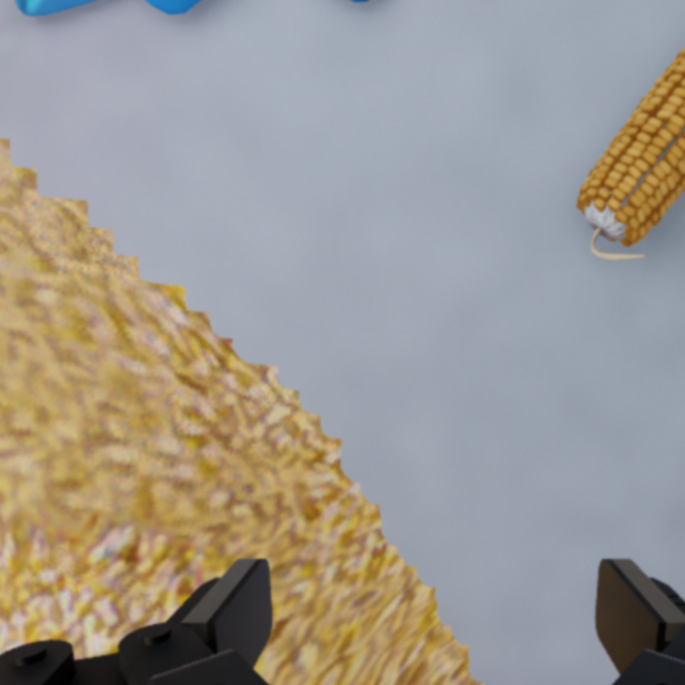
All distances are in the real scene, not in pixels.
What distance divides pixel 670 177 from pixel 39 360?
1.341 ft

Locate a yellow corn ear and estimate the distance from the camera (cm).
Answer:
(641, 166), 33.2 cm

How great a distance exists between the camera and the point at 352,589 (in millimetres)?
381

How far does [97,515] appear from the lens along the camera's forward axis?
0.354 meters

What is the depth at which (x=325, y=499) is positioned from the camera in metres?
0.399

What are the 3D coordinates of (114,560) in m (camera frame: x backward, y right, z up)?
(-0.344, -0.135, -0.141)

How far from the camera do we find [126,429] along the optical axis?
387mm

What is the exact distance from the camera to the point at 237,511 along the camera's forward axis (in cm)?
37.5

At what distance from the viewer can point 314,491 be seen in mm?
399

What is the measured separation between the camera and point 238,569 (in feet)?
0.423

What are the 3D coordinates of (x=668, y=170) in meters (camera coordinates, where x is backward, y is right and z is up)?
(-0.329, 0.193, 0.092)

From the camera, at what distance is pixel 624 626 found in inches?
4.12
